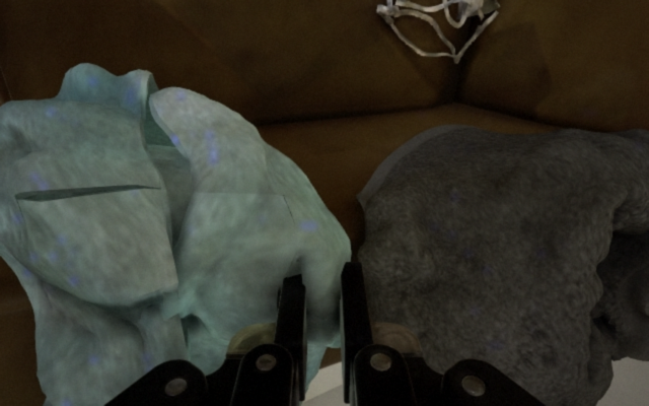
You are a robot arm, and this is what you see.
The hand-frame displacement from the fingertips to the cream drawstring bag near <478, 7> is 17.2 cm to the right, 9.8 cm up and 37.0 cm forward.
